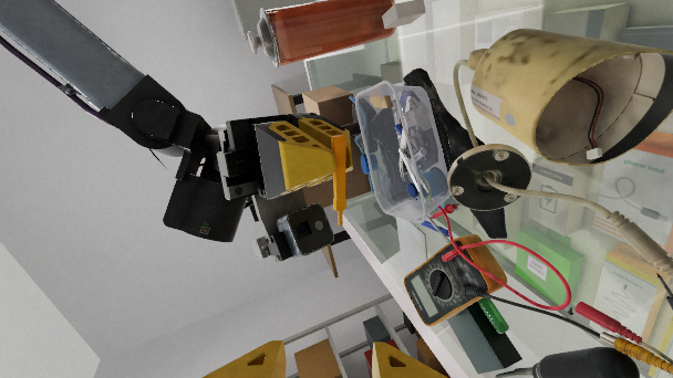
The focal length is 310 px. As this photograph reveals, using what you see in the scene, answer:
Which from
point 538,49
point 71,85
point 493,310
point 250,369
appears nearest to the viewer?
point 250,369

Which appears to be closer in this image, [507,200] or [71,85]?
[507,200]

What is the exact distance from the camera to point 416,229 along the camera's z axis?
1.733ft

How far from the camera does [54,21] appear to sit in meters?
0.294

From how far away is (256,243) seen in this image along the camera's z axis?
0.983 feet

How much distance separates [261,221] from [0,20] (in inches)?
11.80

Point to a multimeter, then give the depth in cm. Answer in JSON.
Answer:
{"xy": [445, 275], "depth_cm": 38.0}

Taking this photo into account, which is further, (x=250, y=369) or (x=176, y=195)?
(x=176, y=195)

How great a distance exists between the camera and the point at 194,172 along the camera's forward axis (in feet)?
1.153

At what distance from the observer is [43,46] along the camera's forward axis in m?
0.292

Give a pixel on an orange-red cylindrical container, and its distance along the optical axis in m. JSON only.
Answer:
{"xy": [312, 32], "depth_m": 0.355}

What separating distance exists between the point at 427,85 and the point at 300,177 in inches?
8.79

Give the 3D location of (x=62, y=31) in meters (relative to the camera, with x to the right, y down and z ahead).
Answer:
(-0.259, -0.149, 0.296)

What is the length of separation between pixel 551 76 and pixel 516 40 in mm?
42

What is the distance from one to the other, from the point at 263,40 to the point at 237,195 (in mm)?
196

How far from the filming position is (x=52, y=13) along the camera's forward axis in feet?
0.966

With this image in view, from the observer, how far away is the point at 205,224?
1.032ft

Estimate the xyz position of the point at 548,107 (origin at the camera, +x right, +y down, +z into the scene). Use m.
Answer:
(0.153, -0.059, 0.223)

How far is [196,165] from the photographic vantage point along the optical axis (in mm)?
350
